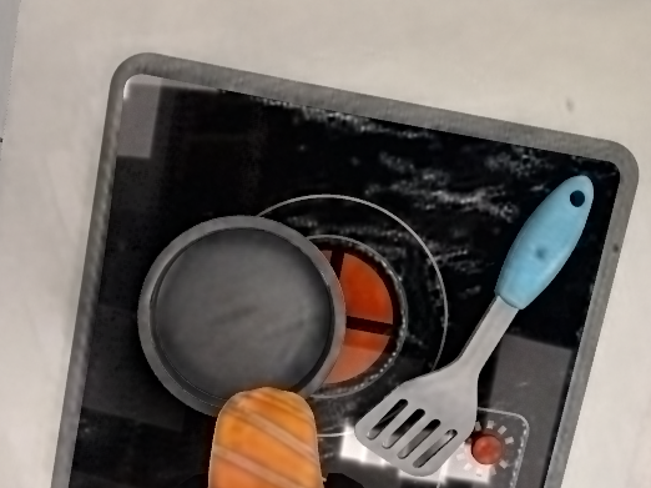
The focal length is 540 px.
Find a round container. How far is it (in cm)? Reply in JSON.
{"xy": [230, 297], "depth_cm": 17.8}
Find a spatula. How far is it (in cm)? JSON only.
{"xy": [558, 215], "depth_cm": 19.0}
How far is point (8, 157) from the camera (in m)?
0.200
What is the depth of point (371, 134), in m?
0.195
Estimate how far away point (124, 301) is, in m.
0.202
